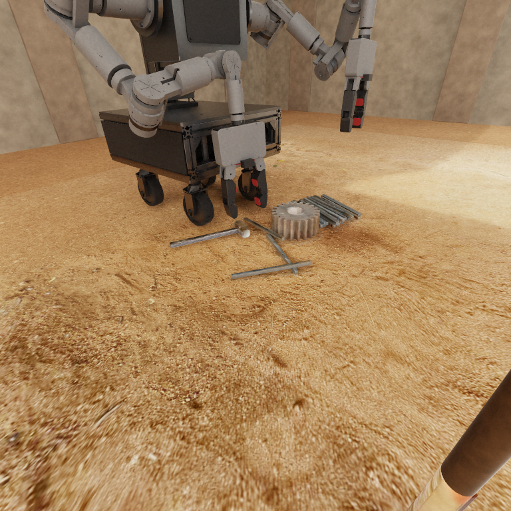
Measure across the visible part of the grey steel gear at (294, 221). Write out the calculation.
Physical size ≈ 17.6 cm
Opposite edges: (271, 221), (319, 221)
Size in pixels = 319 − 271 = 48 px
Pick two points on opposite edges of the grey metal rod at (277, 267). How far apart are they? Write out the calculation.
Physical size ≈ 25.0 cm
Opposite edges: (231, 276), (311, 262)
Size in pixels = √((311 − 231)² + (276 − 262)²) = 81 px
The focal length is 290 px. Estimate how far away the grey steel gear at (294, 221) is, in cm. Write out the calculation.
Depth = focal length × physical size / size in pixels = 290 × 17.6 / 48 = 106.3 cm
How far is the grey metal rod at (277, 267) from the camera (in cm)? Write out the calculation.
Depth = focal length × physical size / size in pixels = 290 × 25.0 / 81 = 89.5 cm
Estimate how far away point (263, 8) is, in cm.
112.6
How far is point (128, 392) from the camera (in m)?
0.549
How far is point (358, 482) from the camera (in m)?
0.423
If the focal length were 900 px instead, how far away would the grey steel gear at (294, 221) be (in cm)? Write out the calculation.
Depth = focal length × physical size / size in pixels = 900 × 17.6 / 48 = 330.0 cm
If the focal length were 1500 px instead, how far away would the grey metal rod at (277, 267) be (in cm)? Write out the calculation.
Depth = focal length × physical size / size in pixels = 1500 × 25.0 / 81 = 463.0 cm
